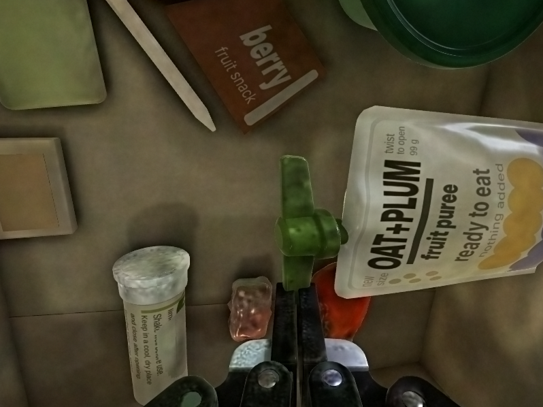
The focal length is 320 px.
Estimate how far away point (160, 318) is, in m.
0.15
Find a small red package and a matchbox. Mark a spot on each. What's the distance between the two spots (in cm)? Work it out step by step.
Small red package: at (259, 60), depth ~ 15.1 cm
Matchbox: at (33, 184), depth ~ 13.9 cm
Offset in the image plane ~ 11.4 cm
Depth offset = 15.1 - 13.9 = 1.2 cm
Straight-line distance = sqrt(offset in the image plane**2 + depth offset**2) = sqrt(11.4**2 + 1.2**2) = 11.5 cm
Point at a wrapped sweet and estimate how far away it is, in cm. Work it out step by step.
Pixel: (248, 322)
Opposite edges: (249, 278), (249, 338)
Apparent size = 338 - 278 = 60 px
Physical size ~ 3.3 cm
Depth = focal length * physical size / apparent size = 320 * 3.3 / 60 = 17.6 cm
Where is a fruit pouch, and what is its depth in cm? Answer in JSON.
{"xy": [488, 197], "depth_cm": 11.0}
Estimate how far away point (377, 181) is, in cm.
10.7
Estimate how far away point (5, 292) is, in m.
0.16
